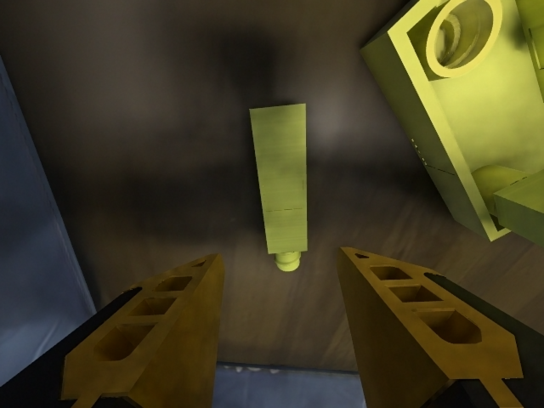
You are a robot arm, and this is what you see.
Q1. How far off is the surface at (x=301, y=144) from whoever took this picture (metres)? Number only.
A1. 0.108

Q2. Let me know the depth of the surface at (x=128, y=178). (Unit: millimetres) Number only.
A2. 147

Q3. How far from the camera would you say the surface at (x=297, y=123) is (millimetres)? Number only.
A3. 103

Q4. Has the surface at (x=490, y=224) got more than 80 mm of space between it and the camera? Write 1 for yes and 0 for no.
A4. 1

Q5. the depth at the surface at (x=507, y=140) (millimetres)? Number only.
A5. 132

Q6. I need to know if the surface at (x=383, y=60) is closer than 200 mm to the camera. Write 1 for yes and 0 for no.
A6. 1

